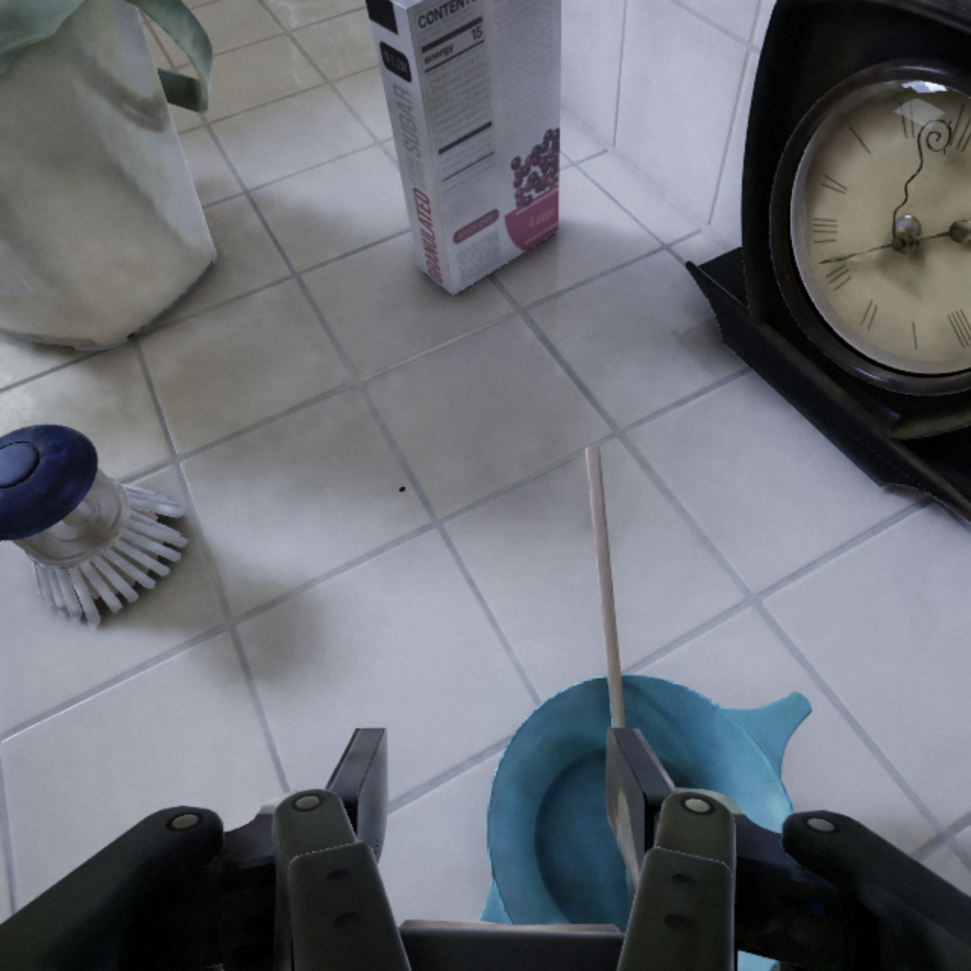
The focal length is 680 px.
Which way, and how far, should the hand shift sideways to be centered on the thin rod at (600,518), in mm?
36 to the right
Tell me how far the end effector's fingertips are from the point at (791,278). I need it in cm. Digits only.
29.0
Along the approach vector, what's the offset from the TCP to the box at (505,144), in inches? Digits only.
8.9
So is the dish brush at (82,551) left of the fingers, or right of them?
left
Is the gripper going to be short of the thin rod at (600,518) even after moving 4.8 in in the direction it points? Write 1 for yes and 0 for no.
0
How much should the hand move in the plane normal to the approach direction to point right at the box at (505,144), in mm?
8 to the right, 254 up
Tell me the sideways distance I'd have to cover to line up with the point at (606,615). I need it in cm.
3.8 to the right
